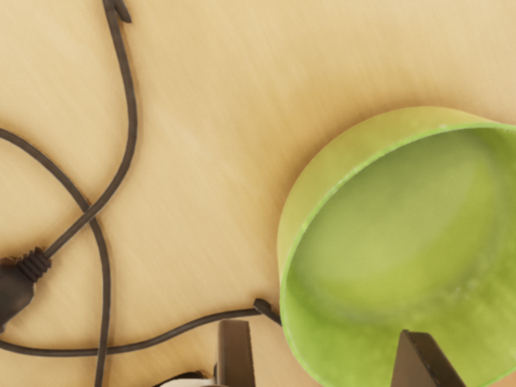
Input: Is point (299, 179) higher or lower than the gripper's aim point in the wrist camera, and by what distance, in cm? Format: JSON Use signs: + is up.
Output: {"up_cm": 2.2}
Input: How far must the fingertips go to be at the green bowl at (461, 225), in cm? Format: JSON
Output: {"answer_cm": 15.4}
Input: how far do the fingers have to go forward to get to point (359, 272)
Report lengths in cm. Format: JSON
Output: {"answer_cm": 13.1}
